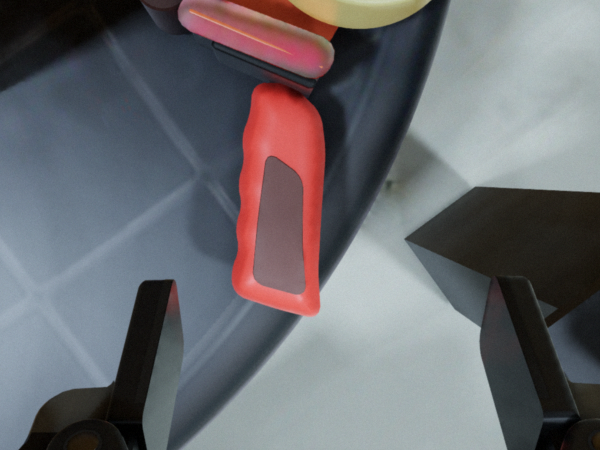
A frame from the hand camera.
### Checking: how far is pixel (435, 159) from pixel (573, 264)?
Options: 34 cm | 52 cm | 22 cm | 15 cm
52 cm

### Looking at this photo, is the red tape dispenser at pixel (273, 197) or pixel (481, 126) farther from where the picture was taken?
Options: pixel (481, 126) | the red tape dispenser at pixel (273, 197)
pixel (481, 126)

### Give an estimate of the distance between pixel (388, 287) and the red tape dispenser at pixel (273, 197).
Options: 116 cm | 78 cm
78 cm

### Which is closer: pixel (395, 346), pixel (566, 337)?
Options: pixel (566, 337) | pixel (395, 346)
pixel (566, 337)

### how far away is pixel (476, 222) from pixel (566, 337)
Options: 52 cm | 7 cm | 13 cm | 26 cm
52 cm

